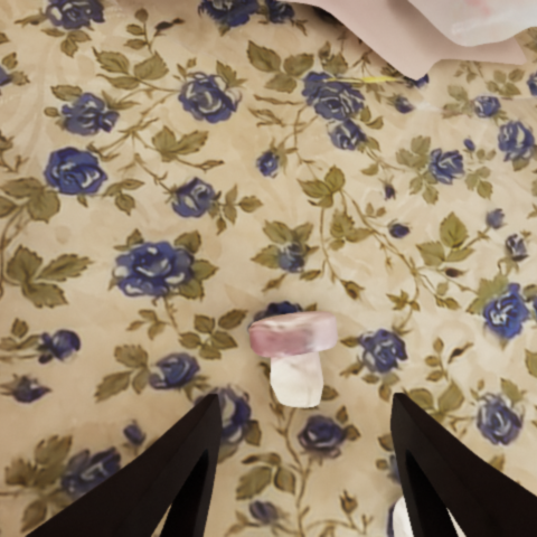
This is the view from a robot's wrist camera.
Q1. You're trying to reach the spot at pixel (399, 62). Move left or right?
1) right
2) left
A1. 1)

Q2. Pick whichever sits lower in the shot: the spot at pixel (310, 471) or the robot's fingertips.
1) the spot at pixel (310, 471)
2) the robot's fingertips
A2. 1)

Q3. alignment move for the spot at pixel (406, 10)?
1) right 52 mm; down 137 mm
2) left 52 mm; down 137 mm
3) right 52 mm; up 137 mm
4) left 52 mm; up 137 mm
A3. 3)

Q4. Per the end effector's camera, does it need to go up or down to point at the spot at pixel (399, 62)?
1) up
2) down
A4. 1)

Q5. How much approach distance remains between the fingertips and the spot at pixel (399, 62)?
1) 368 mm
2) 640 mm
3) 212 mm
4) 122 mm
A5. 4)

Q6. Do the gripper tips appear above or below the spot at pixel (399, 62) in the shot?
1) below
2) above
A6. 1)

